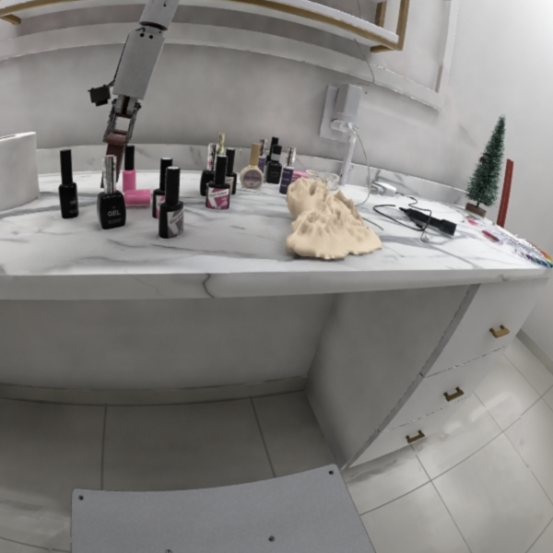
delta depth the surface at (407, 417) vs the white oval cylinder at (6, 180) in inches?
16.4 in, approximately.
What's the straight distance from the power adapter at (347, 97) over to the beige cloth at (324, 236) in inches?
My estimate is 17.3 in.
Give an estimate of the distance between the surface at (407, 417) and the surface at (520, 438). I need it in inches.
Straight line: 40.6 in.
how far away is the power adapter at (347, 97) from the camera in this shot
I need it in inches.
Roughly 22.3 in from the viewpoint.
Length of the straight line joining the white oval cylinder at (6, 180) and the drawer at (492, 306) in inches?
Somewhere around 36.0 in.
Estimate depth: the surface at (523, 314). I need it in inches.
Depth: 25.5 in.
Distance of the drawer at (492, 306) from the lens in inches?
Looks like 20.6 in.
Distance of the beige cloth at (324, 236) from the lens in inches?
13.0 in from the camera.
